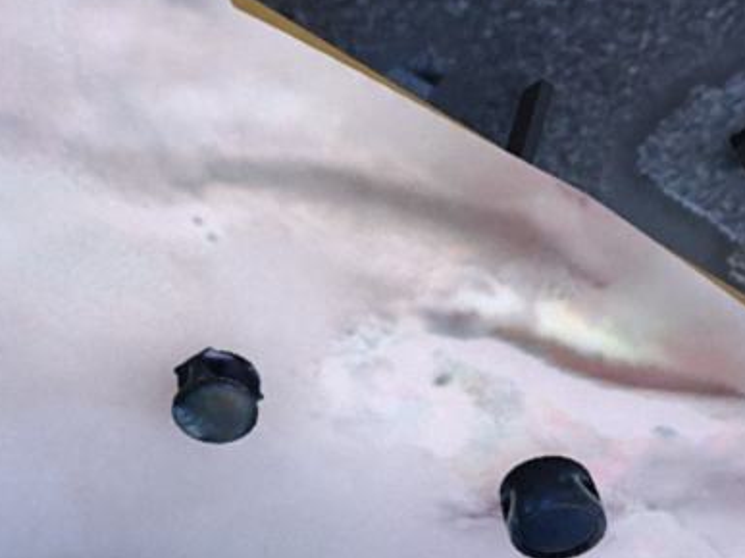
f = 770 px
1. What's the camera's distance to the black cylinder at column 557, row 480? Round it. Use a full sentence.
In camera coordinates, the black cylinder at column 557, row 480 has a depth of 5 inches.
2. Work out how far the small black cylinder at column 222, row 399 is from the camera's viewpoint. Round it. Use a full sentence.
The estimated depth of the small black cylinder at column 222, row 399 from the camera is 4 inches.
